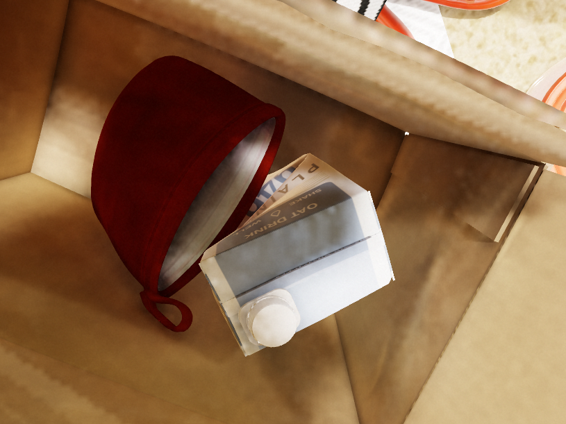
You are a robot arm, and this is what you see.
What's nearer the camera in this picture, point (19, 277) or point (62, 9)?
Of the two, point (19, 277) and point (62, 9), the one nearest the camera is point (19, 277).
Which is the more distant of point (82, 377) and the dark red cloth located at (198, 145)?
Between point (82, 377) and the dark red cloth located at (198, 145), the greater distance from the camera belongs to the dark red cloth located at (198, 145).
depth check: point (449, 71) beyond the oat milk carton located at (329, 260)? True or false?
false
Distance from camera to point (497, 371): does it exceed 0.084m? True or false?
true
